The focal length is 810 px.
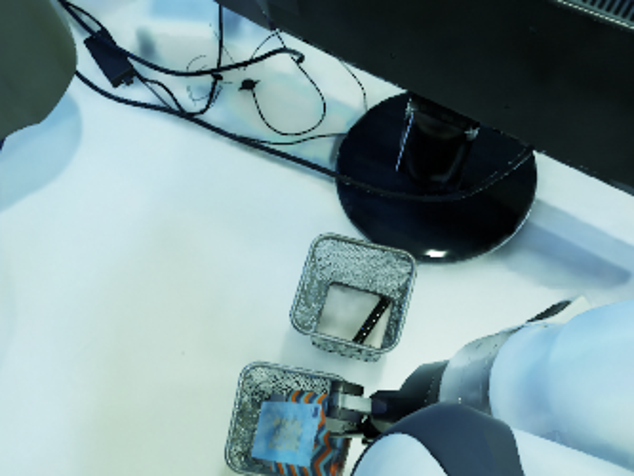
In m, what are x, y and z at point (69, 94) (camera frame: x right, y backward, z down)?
(-0.294, -0.939, -0.170)

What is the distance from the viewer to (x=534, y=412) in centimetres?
41.8

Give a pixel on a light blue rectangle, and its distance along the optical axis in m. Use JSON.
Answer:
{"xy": [297, 423], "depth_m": 0.721}

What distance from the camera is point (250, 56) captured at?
946 mm

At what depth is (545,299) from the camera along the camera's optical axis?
0.834 metres

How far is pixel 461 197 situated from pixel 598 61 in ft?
0.852

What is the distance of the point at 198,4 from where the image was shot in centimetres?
97.4

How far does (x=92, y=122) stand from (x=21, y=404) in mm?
332

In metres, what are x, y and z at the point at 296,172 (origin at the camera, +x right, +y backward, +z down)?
(-0.026, -0.892, -0.070)

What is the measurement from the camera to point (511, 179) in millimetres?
861

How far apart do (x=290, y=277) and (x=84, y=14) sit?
1.369 ft

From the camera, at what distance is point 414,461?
32.9 cm

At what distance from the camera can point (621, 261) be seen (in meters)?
0.845

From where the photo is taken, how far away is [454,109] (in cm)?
71.5

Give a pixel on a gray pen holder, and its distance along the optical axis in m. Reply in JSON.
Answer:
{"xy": [328, 322], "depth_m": 0.830}
